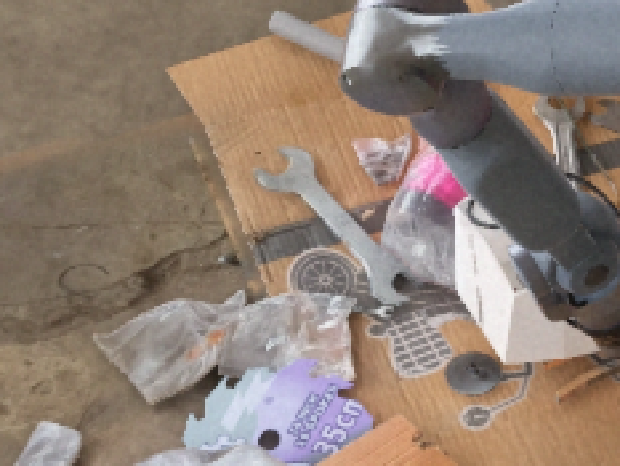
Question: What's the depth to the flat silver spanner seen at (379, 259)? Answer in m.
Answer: ~3.07 meters.

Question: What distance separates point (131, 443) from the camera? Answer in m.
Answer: ~2.96 meters.

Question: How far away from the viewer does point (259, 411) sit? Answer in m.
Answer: ~2.95 meters.

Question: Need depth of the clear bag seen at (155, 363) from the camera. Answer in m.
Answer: ~3.01 meters.

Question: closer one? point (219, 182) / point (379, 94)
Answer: Point (379, 94).

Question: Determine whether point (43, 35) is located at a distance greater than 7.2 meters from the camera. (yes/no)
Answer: No.

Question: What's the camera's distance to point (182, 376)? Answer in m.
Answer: ~2.99 meters.

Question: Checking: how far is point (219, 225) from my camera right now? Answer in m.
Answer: ~3.17 meters.

